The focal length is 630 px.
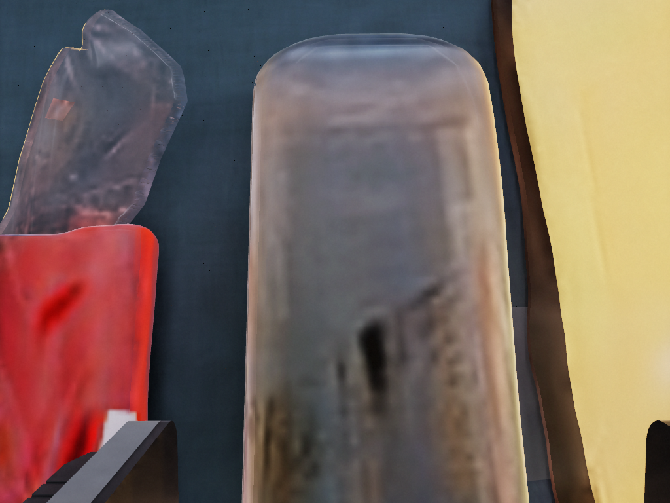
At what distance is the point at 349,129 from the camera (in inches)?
5.51

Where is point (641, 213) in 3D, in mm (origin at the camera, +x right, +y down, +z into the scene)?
(94, -12, 193)

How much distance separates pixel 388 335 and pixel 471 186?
3.7 centimetres

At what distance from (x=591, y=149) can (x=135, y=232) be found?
5.54 inches

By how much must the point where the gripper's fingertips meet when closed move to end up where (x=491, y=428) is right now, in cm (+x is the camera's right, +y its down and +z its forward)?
(1.8, -0.3, 1.7)

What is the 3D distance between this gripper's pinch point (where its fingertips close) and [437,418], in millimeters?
19

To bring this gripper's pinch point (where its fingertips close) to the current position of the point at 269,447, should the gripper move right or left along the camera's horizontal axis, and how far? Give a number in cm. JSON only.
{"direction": "left", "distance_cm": 2.5}

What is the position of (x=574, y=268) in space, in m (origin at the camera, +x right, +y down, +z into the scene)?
(0.071, 0.005, 0.188)

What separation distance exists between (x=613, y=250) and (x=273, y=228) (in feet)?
0.37

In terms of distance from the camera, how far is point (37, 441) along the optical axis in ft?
0.52

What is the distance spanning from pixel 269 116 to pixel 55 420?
9.3 centimetres

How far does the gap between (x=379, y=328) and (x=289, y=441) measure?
0.093 feet

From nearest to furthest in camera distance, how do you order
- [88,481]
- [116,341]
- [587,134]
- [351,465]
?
[88,481]
[351,465]
[116,341]
[587,134]

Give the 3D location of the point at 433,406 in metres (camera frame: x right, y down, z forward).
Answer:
(0.019, 0.030, 0.123)

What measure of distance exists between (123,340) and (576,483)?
0.417 feet

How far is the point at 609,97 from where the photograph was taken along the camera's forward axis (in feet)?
0.67

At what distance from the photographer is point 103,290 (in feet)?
0.55

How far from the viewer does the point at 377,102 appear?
0.465ft

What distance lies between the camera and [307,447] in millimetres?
121

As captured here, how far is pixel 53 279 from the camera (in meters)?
0.17

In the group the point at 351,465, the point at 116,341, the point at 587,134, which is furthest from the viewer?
the point at 587,134

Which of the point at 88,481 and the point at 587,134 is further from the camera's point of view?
the point at 587,134

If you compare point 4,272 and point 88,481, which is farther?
point 4,272

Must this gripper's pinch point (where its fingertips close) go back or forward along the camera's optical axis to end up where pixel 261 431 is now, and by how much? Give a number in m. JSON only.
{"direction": "forward", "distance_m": 0.018}

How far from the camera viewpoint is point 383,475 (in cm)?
11.9

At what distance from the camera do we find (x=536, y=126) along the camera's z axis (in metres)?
0.20

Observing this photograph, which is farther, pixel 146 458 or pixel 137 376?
pixel 137 376
